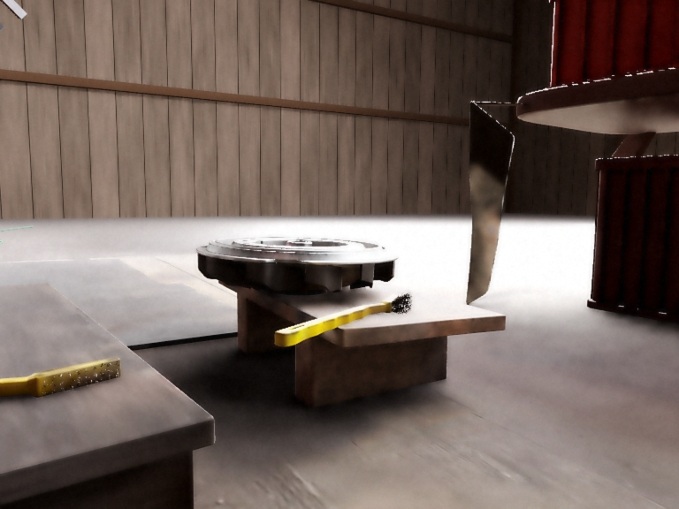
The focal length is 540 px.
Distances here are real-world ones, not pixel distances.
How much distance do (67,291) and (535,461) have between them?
89.4 centimetres

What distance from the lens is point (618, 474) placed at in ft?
1.20

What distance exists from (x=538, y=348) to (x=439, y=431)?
0.957ft

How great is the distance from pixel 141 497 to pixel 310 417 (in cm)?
21.7

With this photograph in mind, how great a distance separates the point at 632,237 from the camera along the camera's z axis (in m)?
0.85

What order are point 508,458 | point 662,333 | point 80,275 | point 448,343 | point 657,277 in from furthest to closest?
1. point 80,275
2. point 657,277
3. point 662,333
4. point 448,343
5. point 508,458

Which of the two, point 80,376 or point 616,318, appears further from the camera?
point 616,318

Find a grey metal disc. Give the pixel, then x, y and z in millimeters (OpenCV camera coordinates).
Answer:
(273, 259), at (-58, 4, 476)

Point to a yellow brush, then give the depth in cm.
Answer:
(402, 305), 47.4 cm

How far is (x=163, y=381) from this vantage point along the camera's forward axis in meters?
0.28

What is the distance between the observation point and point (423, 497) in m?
0.34

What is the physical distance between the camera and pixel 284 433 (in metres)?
0.42

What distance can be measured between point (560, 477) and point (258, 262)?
0.28 m

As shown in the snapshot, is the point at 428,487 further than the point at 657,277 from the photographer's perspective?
No

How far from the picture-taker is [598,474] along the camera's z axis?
0.36 m

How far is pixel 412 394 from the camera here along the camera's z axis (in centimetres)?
50.8

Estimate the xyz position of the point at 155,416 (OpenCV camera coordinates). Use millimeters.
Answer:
(-81, 71, 236)

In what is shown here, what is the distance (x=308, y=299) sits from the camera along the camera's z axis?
0.53m

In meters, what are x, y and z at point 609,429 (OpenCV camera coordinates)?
(0.219, 0.141, 0.435)
